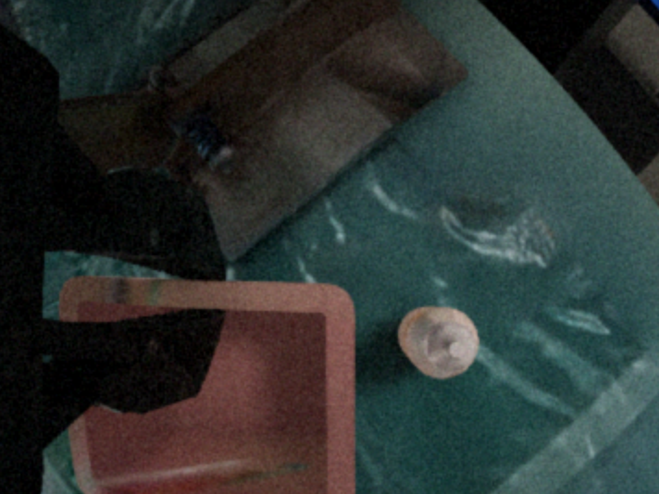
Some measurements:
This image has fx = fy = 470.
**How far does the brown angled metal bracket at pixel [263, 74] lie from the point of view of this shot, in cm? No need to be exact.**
27 centimeters.

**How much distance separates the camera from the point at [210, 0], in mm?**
328 millimeters.

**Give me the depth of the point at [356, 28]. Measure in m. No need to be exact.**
0.29 meters.

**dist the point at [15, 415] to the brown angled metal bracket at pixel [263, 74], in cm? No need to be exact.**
24 centimeters.

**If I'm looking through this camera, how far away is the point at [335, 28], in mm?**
274 millimeters.

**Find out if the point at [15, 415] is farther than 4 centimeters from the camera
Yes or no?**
Yes.

